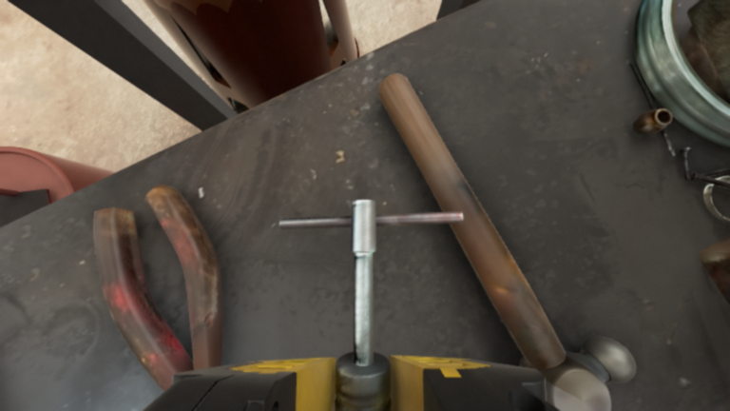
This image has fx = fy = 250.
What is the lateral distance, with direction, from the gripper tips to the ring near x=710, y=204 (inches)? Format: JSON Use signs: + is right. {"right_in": 9.1}
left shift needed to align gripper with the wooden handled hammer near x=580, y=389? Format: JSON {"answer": false}
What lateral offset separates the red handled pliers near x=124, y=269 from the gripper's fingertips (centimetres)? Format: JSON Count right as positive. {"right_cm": -14.5}
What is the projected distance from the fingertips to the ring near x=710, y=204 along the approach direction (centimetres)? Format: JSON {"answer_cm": 5.0}
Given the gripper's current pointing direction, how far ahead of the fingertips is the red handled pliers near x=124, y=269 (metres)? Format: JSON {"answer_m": 0.040}
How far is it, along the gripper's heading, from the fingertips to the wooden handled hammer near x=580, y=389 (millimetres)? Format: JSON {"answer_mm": 23}
